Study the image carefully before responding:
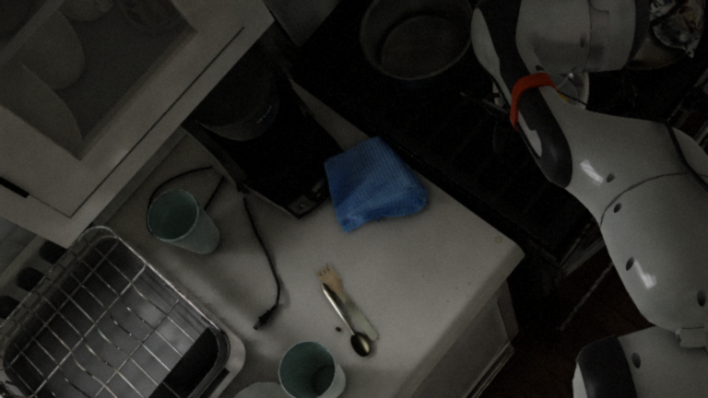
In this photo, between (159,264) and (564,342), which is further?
(564,342)

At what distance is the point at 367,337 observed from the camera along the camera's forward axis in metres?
1.40

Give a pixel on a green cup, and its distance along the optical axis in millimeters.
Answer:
[194,241], 1428 millimeters

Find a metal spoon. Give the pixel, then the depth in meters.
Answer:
[361,341], 1.401 meters

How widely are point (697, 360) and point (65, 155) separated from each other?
0.67m

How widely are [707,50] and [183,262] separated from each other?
0.96m

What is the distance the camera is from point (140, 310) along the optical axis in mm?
1496

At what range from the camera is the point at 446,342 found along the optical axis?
1.38 m

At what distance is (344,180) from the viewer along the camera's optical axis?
4.869 ft

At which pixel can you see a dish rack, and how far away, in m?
(138,332), 1.482 m

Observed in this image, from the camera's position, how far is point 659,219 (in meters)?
0.70

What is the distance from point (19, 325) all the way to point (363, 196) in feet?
2.05

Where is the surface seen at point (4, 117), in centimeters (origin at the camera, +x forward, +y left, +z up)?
(83.9, 34.3, 8.0)

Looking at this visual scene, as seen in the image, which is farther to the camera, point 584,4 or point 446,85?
point 446,85

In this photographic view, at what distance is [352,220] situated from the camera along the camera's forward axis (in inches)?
57.93

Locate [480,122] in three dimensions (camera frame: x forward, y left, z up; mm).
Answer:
(1448, -215, 129)

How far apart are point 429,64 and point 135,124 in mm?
647

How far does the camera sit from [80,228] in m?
1.03

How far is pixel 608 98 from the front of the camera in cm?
147.4

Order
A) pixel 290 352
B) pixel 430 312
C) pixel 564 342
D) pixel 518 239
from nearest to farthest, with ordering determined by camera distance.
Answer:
pixel 290 352 < pixel 430 312 < pixel 518 239 < pixel 564 342

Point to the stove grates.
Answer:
(515, 216)

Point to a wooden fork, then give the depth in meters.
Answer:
[326,278], 1.450 meters

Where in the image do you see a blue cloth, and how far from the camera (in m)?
(379, 177), 1.481 m
